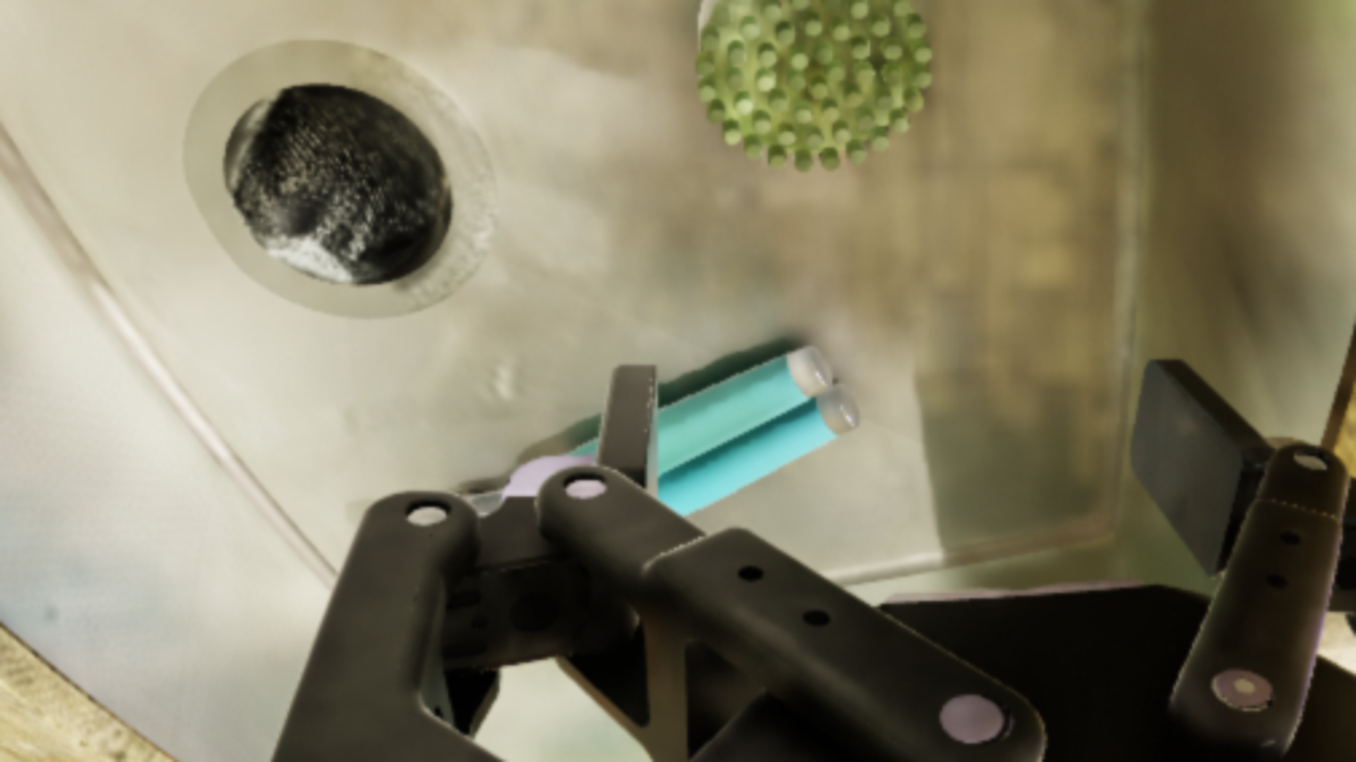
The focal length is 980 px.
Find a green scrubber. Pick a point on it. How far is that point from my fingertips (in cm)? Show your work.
Where the fingertips would meet: at (896, 384), depth ≈ 17.3 cm
Green scrubber: at (820, 73), depth ≈ 25.8 cm
Forward = object depth − fingertip depth = 25.8 − 17.3 = 8.5 cm
Right of the fingertips ≈ -0.4 cm
Down from the fingertips ≈ -7.6 cm
Total distance = √(forward² + right² + down²) = √(8.5² + (-0.4)² + (-7.6)²) = 11.4 cm
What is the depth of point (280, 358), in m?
0.37
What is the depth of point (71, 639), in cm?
28.4
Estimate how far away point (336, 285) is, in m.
0.34
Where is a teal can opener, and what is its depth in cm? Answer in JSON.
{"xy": [750, 436], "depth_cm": 37.4}
